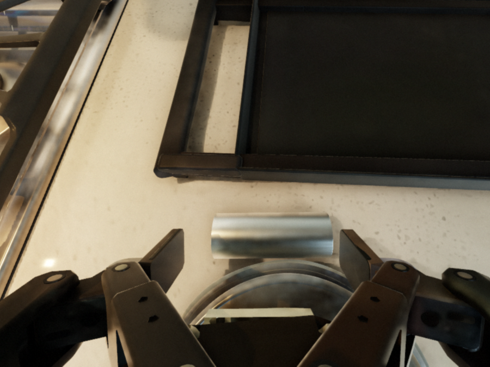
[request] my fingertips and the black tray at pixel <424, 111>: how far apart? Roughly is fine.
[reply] Close to 18 centimetres.
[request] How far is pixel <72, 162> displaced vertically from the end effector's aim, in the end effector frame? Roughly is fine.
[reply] Around 4 centimetres up, I think.
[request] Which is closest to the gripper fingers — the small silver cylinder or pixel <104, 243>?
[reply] The small silver cylinder, it's closer.
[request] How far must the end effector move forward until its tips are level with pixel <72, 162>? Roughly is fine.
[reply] Around 7 centimetres forward.
